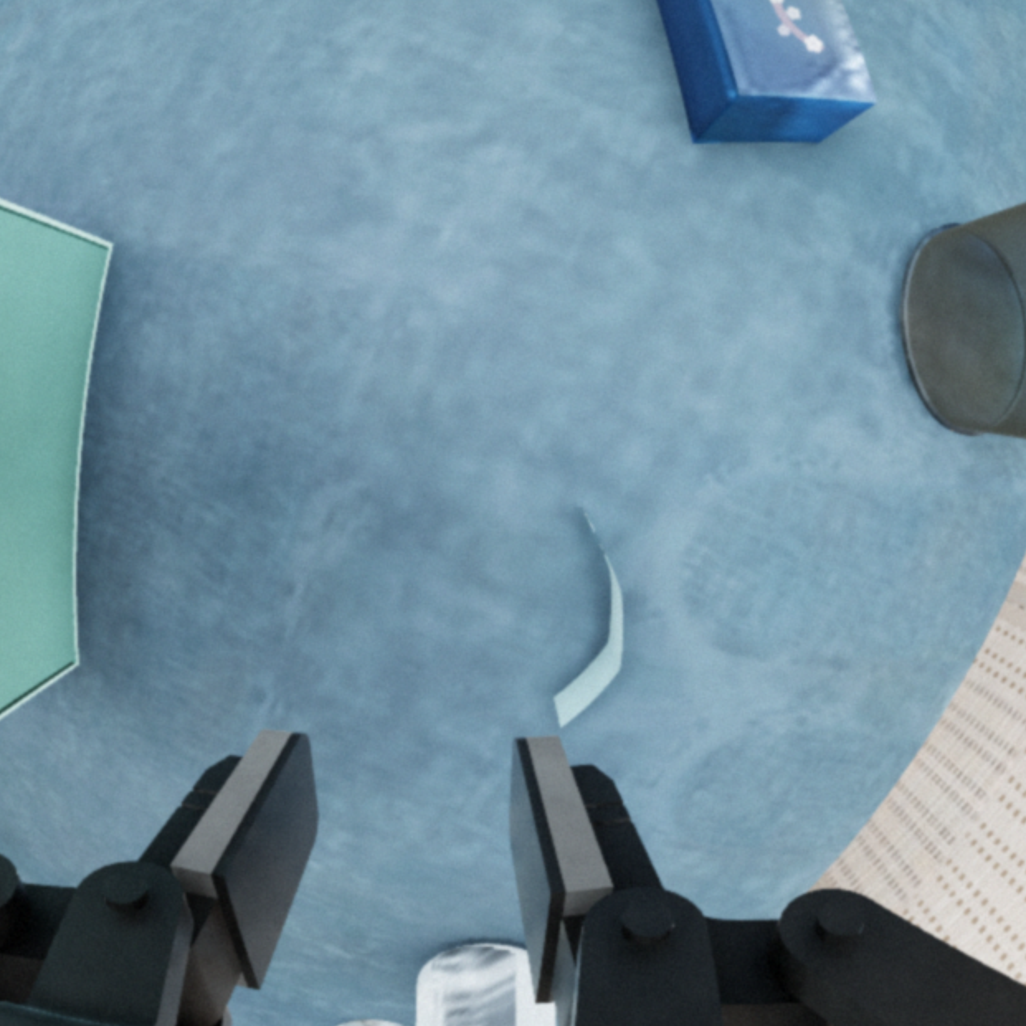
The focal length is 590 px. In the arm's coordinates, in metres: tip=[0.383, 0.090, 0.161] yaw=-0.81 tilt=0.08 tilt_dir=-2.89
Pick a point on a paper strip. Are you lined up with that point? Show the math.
Paper strip: at (587, 688)
Going straight down, the gripper lands at: (446, 584)
Offset right in the picture ≈ 0.046 m
Offset up in the picture ≈ -0.033 m
Picture right, in the arm's axes = (cos(yaw), sin(yaw)) = (cos(-0.81), sin(-0.81)) = (0.689, -0.724)
Picture up, in the arm's axes = (-sin(yaw), cos(yaw)) = (0.724, 0.689)
Move = offset right * picture right + offset up * picture up = 0.046 * (0.689, -0.724) + (-0.033) * (0.724, 0.689) = (0.008, -0.056) m
Goal = tip + move = (0.383, 0.090) + (0.008, -0.056) = (0.391, 0.034) m
Distance to move = sqrt(0.008^2 + (-0.056)^2) = 0.057 m
Lined up (within 0.02 m)? 0.057 >= 0.02, so no
